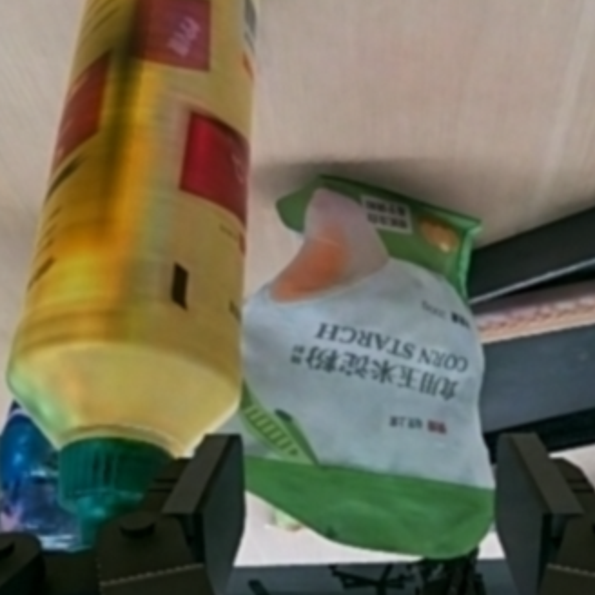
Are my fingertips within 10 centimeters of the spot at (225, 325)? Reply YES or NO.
YES

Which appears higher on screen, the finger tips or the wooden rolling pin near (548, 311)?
the wooden rolling pin near (548, 311)

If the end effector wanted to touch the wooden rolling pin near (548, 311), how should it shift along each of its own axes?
right 11.6 centimeters, down 3.9 centimeters, forward 33.8 centimeters

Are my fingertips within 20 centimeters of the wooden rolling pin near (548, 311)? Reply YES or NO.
NO

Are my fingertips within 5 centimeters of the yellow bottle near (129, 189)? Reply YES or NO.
NO

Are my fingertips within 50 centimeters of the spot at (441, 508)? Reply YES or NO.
YES

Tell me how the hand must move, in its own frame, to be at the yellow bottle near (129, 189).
left 6.3 centimeters, up 5.3 centimeters, forward 6.5 centimeters

